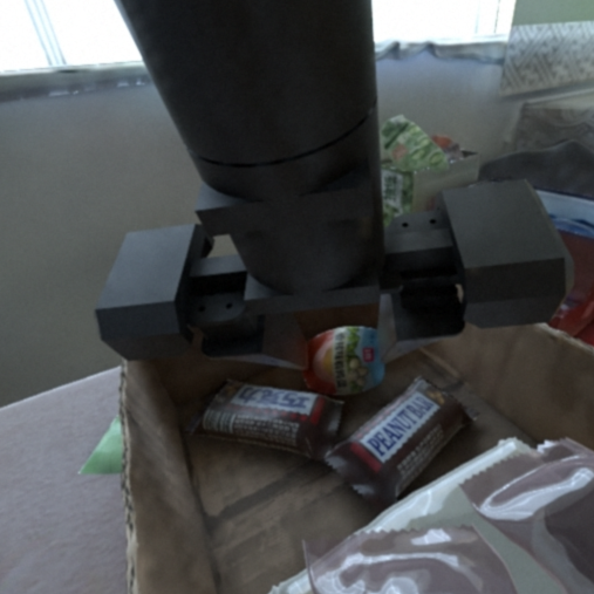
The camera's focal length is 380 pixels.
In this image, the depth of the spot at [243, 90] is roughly 8.0 cm.
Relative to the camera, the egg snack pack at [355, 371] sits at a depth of 21.5 cm.
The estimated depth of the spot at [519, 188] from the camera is 14.7 cm.
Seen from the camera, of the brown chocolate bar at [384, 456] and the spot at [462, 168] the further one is the spot at [462, 168].
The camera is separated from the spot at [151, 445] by 16.9 cm.
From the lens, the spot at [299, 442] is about 18.7 cm away.
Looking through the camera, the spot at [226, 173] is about 10.0 cm away.
